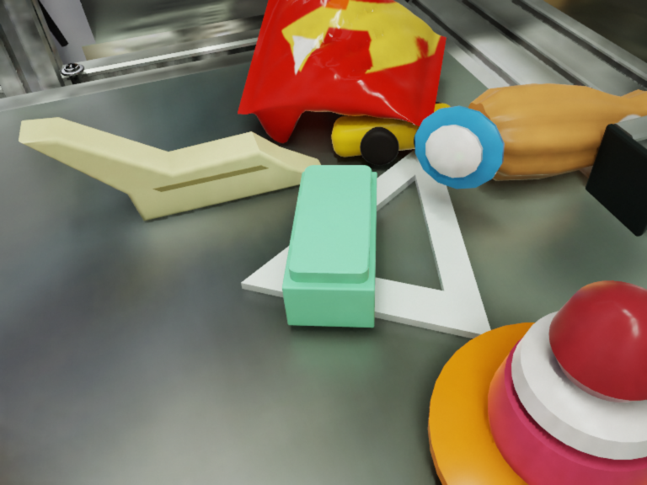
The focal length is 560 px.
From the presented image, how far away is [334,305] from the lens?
6.56 inches

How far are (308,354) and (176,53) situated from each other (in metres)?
0.231

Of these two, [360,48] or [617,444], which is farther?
[360,48]

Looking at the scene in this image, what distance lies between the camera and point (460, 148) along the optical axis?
181 mm

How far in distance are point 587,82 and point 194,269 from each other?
8.54 inches

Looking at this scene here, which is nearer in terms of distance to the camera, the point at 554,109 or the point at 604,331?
the point at 604,331

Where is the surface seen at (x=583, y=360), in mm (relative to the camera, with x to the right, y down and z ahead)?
(48, 22, 103)

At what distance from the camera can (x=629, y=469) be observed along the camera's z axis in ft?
0.356

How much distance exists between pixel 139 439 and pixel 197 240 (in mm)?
79

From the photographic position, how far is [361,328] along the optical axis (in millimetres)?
178

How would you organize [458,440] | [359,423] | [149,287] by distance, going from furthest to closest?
[149,287] > [359,423] > [458,440]

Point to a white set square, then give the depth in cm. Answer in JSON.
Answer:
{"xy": [460, 316], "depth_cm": 17.5}

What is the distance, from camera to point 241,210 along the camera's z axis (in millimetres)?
223

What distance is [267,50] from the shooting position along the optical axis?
0.253 meters

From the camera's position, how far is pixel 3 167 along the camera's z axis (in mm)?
253

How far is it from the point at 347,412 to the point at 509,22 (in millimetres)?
275

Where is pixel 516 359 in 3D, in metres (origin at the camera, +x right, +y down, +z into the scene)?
(0.042, 0.025, 0.121)

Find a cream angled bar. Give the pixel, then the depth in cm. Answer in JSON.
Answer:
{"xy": [216, 172], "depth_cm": 21.4}

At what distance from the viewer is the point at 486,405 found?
137 millimetres

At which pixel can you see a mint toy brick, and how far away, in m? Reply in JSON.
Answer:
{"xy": [323, 243], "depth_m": 0.168}
